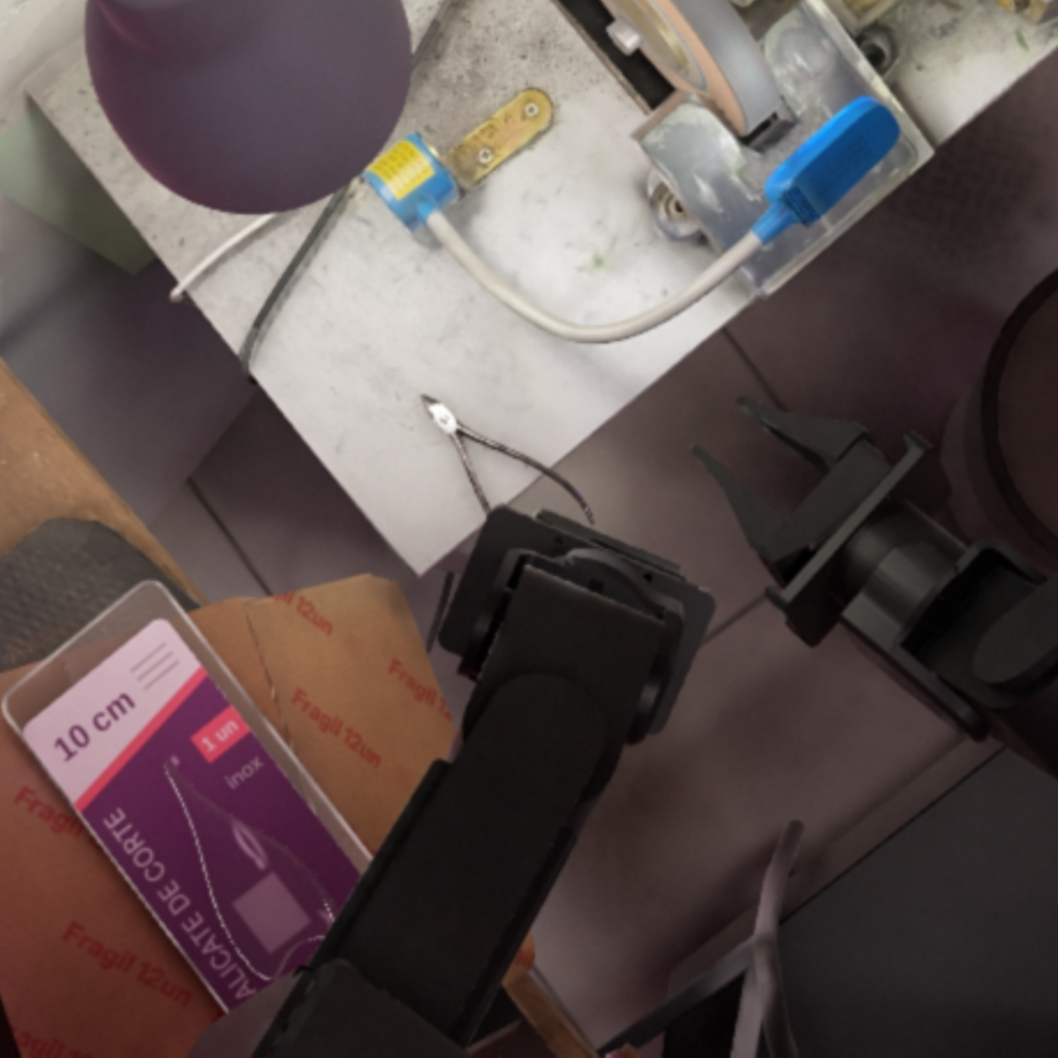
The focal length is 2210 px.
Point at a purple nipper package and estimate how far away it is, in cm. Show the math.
Pixel: (197, 847)
Opposite edges: (110, 859), (276, 732)
Apparent span = sqrt((276 - 110)^2 + (859 - 732)^2) = 209 px
Real span: about 9.5 cm
Distance from the camera = focal length * real span / apparent span = 2210 * 9.5 / 209 = 100.5 cm
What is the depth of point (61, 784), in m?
1.011
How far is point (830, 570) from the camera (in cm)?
101.0
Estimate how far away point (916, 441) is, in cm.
100.7
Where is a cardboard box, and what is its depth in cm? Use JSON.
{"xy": [44, 964], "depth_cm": 101.4}
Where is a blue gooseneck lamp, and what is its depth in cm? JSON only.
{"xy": [393, 176], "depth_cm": 107.5}
